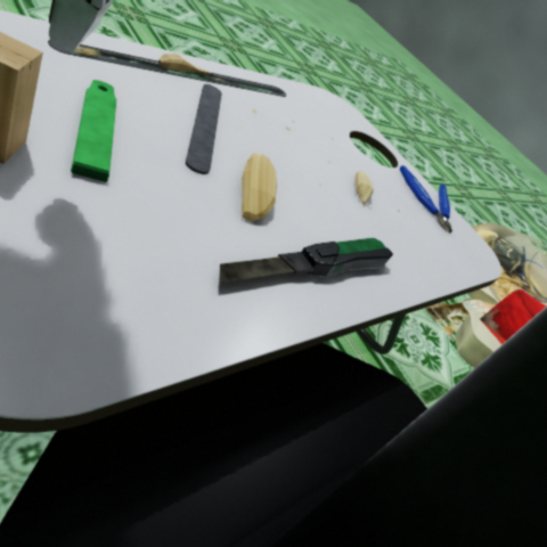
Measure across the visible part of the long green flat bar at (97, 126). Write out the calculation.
True span: about 3.6 cm
Edges: (79, 125), (113, 128)
Span in pixels = sqrt((113 - 79)^2 + (128 - 125)^2) = 34 px
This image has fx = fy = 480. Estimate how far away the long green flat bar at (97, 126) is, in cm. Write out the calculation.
Distance = focal length * true span / span in pixels = 480 * 3.6 / 34 = 50.8 cm
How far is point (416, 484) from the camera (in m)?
0.281
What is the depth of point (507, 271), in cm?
166.0
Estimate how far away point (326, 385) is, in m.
0.597
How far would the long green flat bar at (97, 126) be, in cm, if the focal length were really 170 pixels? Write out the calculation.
Distance = focal length * true span / span in pixels = 170 * 3.6 / 34 = 18.0 cm
